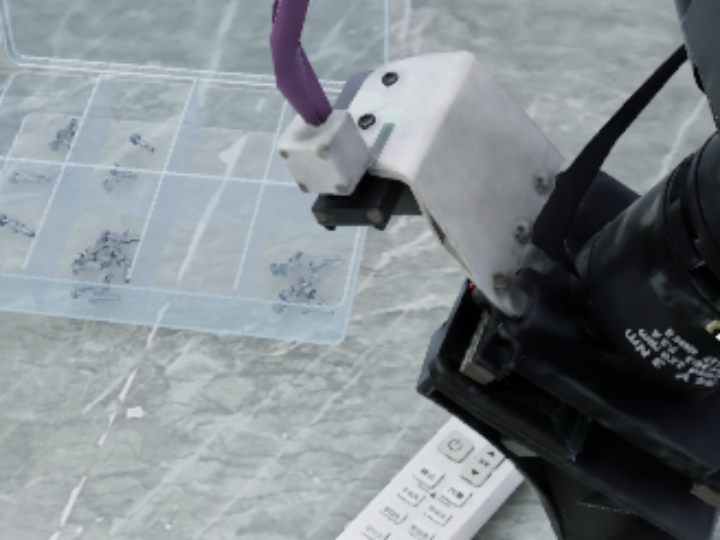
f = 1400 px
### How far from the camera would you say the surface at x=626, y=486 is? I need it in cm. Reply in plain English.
41.0cm or so.

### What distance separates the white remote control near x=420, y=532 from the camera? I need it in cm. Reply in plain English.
54.3cm.

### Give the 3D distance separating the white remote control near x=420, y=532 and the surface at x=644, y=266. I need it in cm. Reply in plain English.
They're about 20.7cm apart.

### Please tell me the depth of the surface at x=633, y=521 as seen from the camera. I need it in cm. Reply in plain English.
About 45.4cm.

